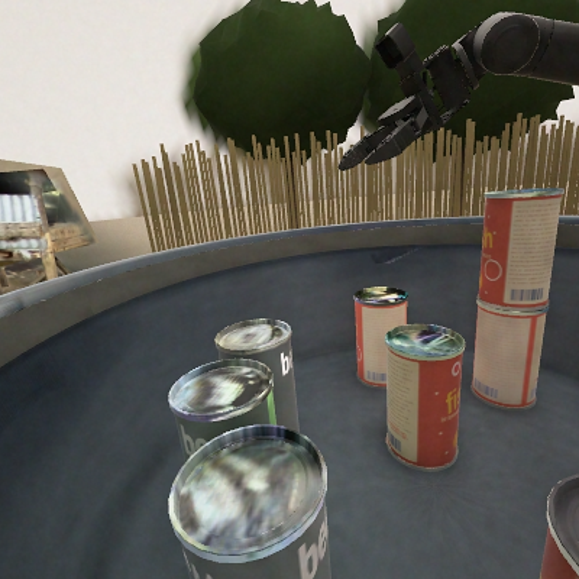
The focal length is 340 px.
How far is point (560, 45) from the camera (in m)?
0.50
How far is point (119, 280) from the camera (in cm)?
26.2
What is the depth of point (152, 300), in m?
0.28
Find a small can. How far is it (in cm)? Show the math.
Location: (504, 249)
Edges: (516, 311), (524, 189)
Apparent size = sqrt((524 - 516)^2 + (311 - 189)^2) = 122 px
True size ≈ 8.9 cm
Depth = focal length * true size / apparent size = 340 * 8.9 / 122 = 24.8 cm
